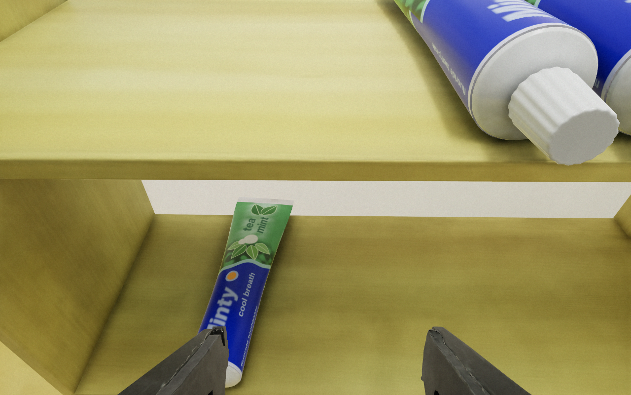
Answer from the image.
Q: In the picture from the camera on the wrist, what's the up/down difference between pixel [618, 151] and the gripper's direction line?
A: Looks like 3.9 cm up.
Q: Along the hand's own axes, what displacement gets it to pixel [350, 368]?
A: Shift 1.7 cm right, 12.1 cm down and 10.5 cm forward.
Q: Tell me the sideways distance I'd have to cover to line up with the toothpaste tube @ [267, 217].
A: Best guess: 4.7 cm left.
Q: Quick one: lateral offset from the jaws to pixel [618, 151]?
A: From here, 8.4 cm right.
